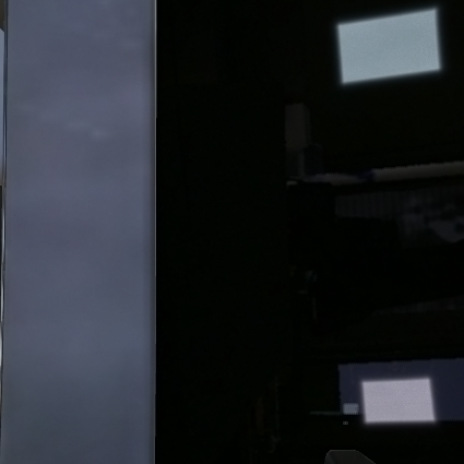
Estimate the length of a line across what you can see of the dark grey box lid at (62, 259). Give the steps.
Physical size: about 3.1 cm
Edges: (1, 259), (156, 260)
Apparent size = sqrt((156 - 1)^2 + (260 - 259)^2) = 155 px
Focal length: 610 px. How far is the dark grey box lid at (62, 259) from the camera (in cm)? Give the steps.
Distance from the camera = focal length * physical size / apparent size = 610 * 3.1 / 155 = 12.2 cm
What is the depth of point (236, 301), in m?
0.408
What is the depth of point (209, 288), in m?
0.412
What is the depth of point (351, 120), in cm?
38.0
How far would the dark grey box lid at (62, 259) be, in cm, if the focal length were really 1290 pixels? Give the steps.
Distance from the camera = focal length * physical size / apparent size = 1290 * 3.1 / 155 = 25.8 cm
